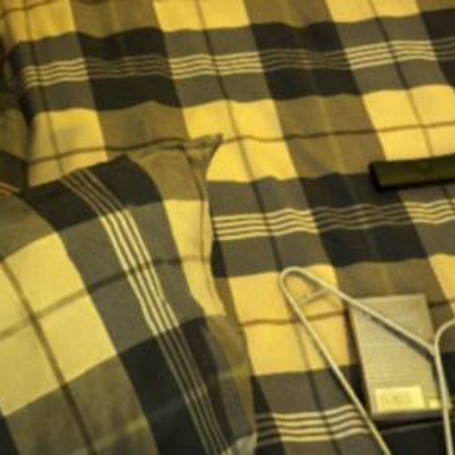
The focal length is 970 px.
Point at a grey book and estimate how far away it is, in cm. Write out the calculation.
Pixel: (392, 386)
Edges: (358, 366), (431, 354)
Apparent span = sqrt((431 - 358)^2 + (366 - 354)^2) = 74 px
Physical span ≈ 9.8 cm
Depth = focal length * physical span / apparent span = 970 * 9.8 / 74 = 128.5 cm
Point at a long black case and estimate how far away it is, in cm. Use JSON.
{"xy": [411, 176], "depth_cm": 149.8}
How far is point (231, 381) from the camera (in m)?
1.16
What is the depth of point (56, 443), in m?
1.01
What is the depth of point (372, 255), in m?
1.42
